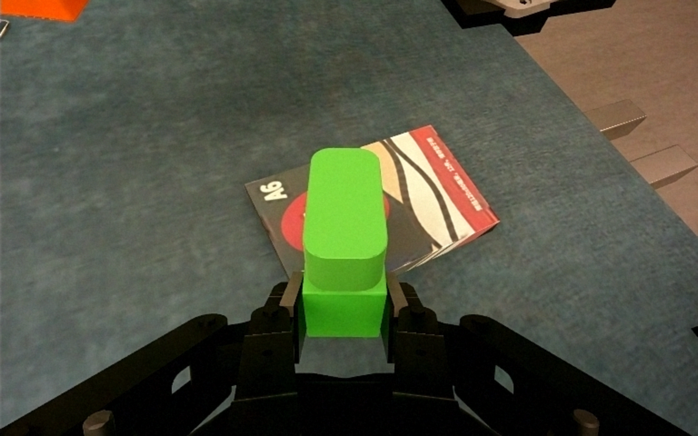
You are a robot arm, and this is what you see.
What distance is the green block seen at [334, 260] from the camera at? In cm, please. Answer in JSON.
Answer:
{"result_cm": 11.5}
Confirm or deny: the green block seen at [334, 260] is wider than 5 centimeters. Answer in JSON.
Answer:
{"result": false}
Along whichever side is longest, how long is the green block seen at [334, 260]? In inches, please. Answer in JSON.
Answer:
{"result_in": 3.2}
